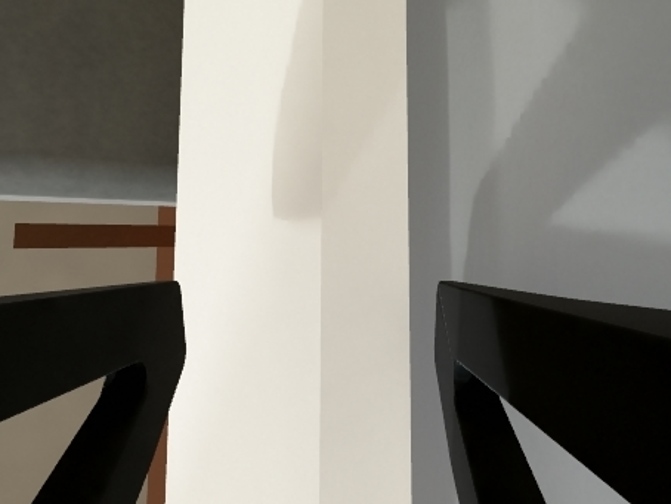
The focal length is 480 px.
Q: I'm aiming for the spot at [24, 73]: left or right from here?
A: Left
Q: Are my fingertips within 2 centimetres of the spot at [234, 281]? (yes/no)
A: No
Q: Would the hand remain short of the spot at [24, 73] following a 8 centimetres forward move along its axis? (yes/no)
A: Yes
